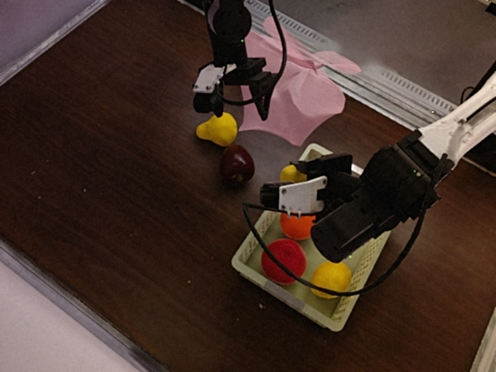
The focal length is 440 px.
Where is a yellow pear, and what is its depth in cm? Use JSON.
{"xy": [220, 132], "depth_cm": 89.0}
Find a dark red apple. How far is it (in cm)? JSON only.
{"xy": [238, 163], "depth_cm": 84.5}
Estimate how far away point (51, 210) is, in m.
0.85
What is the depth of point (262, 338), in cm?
76.8
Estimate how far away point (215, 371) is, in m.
0.74
